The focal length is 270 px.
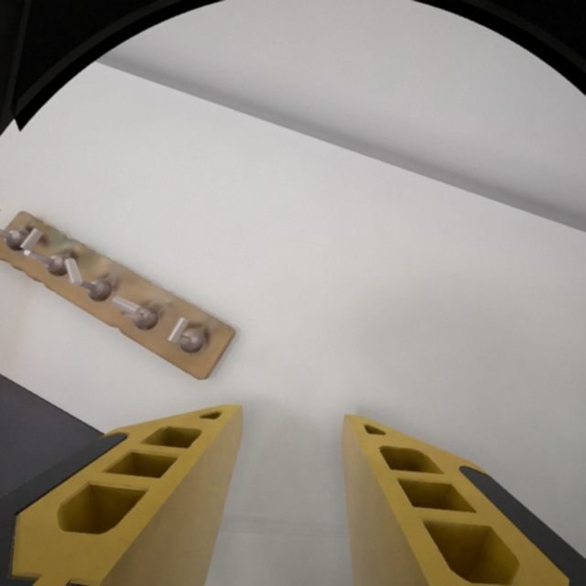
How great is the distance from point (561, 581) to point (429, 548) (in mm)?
16

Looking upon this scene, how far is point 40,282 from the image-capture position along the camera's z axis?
119 millimetres

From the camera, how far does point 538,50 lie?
1.1cm

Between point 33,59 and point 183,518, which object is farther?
point 183,518

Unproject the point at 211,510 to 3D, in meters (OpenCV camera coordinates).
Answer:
(-0.020, 0.054, 0.068)

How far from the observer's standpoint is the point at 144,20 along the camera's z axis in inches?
0.48

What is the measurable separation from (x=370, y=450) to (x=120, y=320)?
0.339 feet

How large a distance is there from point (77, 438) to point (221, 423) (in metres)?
0.071

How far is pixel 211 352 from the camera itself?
0.351 feet

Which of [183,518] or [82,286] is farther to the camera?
[82,286]

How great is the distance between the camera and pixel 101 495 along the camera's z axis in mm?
49

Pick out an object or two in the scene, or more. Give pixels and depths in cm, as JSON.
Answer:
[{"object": "wooden strip", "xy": [196, 341], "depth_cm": 10.4}]

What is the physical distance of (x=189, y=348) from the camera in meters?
0.104

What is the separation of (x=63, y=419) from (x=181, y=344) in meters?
0.055

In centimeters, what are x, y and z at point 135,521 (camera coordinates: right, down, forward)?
(-2.3, 3.4, 4.0)

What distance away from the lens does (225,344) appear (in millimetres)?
108

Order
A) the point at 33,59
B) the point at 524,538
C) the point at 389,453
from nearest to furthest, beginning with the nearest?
the point at 33,59
the point at 524,538
the point at 389,453

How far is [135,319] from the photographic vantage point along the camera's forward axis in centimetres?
10.7
